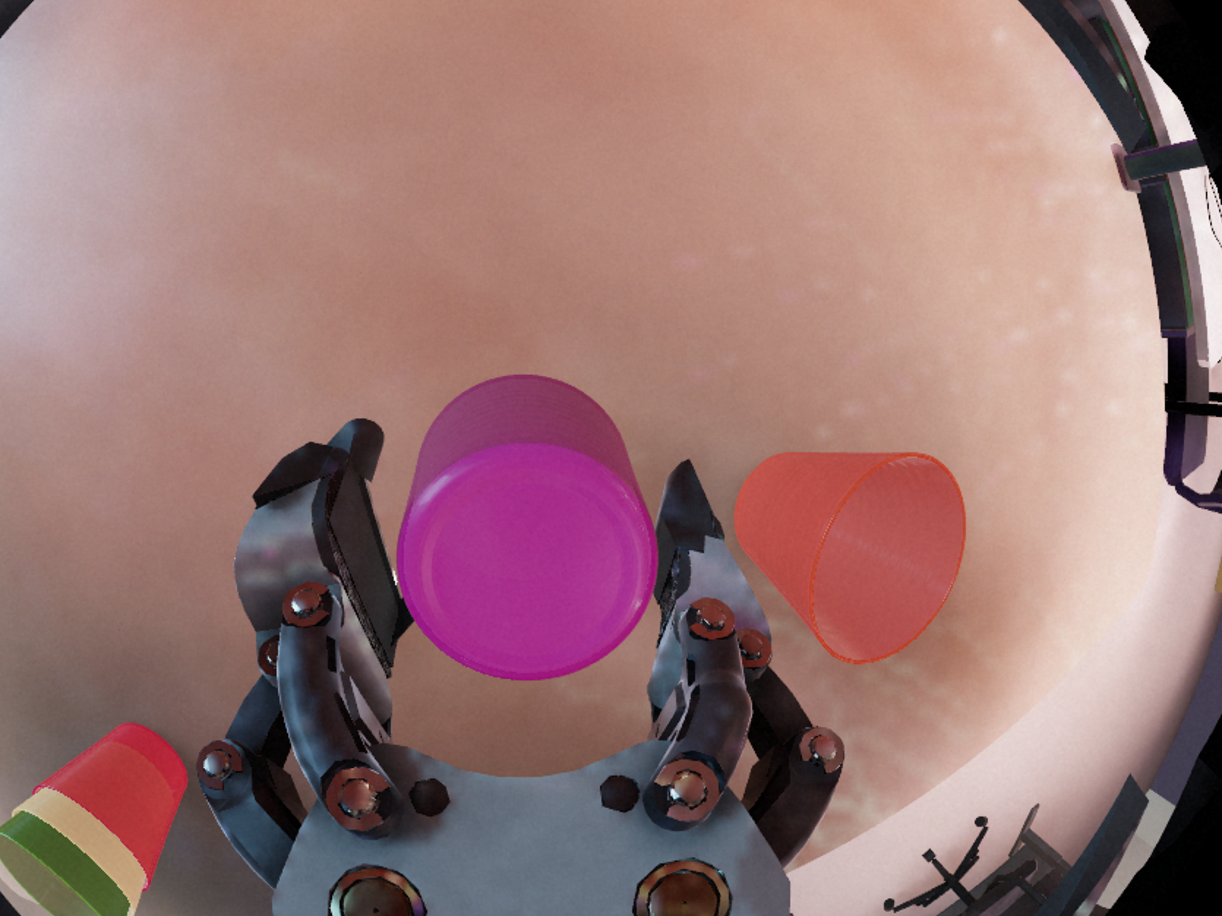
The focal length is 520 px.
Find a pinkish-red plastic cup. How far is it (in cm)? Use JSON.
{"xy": [141, 787], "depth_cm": 16.0}
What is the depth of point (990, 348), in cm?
24.1
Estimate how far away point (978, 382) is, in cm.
24.2
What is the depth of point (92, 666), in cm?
19.2
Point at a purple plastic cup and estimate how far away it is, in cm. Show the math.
Position in the image: (496, 514)
Endpoints: (398, 574), (639, 487)
Span in the image = √((639 − 398)² + (574 − 487)²) = 256 px
Real span ≈ 5.3 cm
Distance = focal length × real span ÷ span in the image = 520 × 5.3 ÷ 256 = 10.8 cm
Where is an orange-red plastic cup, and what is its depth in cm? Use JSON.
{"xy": [824, 549], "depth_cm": 22.4}
